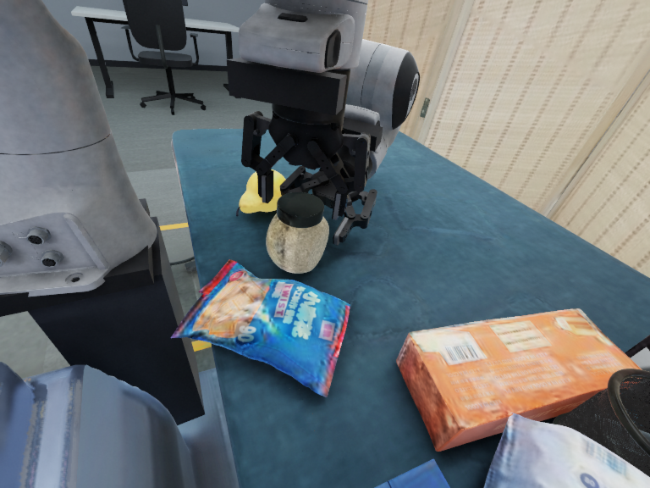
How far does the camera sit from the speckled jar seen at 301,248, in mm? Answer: 369 mm
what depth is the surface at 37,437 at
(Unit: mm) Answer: 268 mm
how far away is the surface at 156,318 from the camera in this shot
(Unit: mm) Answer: 426 mm
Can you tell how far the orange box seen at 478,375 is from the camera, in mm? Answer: 266 mm
